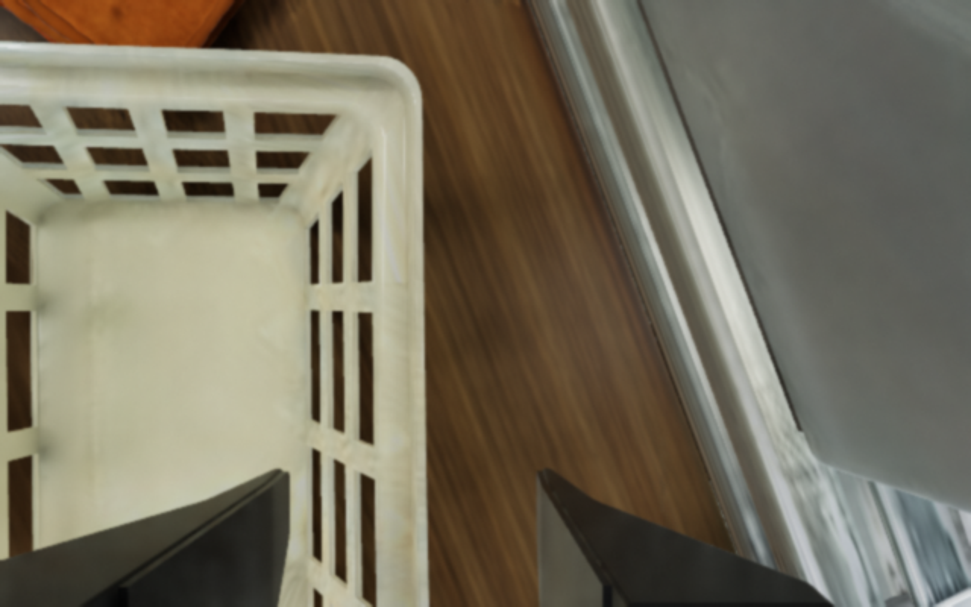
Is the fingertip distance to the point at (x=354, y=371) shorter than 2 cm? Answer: nope
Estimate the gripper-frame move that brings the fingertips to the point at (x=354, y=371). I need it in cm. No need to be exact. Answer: left: 1 cm, up: 2 cm, forward: 3 cm
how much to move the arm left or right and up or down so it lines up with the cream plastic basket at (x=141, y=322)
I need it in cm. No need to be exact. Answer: left: 7 cm, up: 3 cm
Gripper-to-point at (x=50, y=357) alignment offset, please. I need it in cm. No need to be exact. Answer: left: 9 cm, up: 2 cm
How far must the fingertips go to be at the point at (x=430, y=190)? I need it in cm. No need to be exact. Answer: roughly 9 cm
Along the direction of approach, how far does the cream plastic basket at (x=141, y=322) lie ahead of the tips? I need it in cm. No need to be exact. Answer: roughly 6 cm
